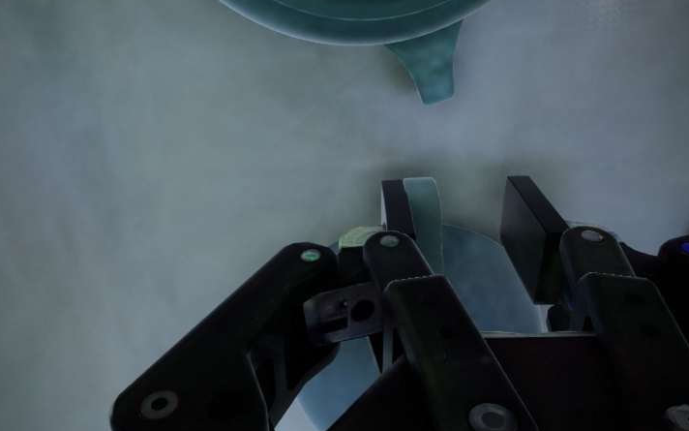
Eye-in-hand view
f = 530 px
greater camera distance (the point at (x=430, y=220), the point at (x=382, y=277)) = the point at (x=430, y=220)
lens-to-point at (x=638, y=306) distance = 9.2cm
extra camera distance the point at (x=549, y=280) compared to the point at (x=443, y=315) = 4.5cm
the point at (x=364, y=13) distance from viewpoint = 8.4cm
the point at (x=457, y=335) depth (from camera) = 8.7cm
Distance (the point at (x=457, y=335), the point at (x=430, y=220)) = 6.5cm
